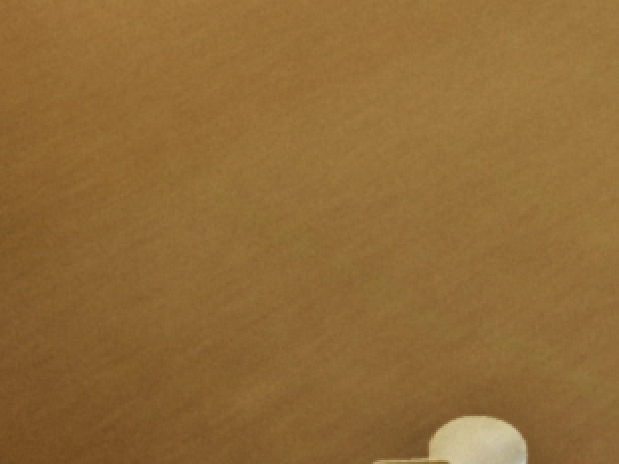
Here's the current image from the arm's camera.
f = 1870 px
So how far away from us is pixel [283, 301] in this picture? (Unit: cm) ~26.3 cm
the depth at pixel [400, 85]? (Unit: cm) ~30.6 cm
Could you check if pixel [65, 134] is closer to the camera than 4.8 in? no
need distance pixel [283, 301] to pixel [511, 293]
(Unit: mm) ~32 mm
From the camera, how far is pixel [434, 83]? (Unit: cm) ~30.6 cm
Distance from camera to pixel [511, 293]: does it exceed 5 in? yes
